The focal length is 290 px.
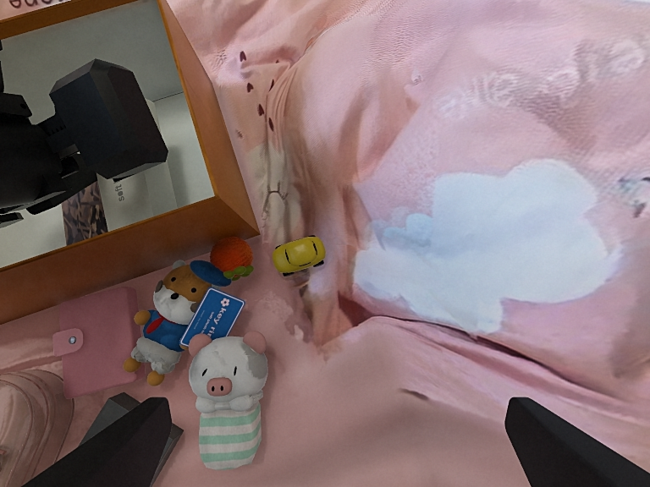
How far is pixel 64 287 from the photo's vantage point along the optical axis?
10.17 inches

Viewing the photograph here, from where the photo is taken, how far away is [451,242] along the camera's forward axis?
0.204 meters

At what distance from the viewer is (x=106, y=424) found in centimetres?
25.8

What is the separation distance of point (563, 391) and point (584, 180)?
0.409ft

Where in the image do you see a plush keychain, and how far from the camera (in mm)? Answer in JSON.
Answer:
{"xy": [180, 309], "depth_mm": 259}

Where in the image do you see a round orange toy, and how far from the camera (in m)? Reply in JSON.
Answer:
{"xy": [236, 265], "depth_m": 0.273}

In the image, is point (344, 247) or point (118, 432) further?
point (344, 247)

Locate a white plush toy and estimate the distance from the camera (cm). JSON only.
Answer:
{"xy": [234, 426], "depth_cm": 23.9}

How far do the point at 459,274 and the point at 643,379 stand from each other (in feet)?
0.337

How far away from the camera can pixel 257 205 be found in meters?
0.322

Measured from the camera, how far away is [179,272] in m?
0.271

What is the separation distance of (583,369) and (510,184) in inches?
4.49

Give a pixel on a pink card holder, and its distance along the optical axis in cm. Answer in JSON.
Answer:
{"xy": [87, 340], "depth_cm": 27.8}

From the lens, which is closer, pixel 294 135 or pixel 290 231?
pixel 294 135

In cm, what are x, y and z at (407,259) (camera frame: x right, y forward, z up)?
(6.8, 24.0, -1.3)

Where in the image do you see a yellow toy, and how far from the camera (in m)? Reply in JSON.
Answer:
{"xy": [310, 247], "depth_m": 0.286}

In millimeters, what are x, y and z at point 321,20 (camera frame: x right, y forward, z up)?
(-4, 336, 256)

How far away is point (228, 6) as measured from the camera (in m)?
0.358

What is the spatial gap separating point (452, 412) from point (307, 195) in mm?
239

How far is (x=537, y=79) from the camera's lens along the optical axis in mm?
187

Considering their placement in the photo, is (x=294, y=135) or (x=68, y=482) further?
(x=294, y=135)

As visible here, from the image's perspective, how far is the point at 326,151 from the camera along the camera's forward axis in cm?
27.4
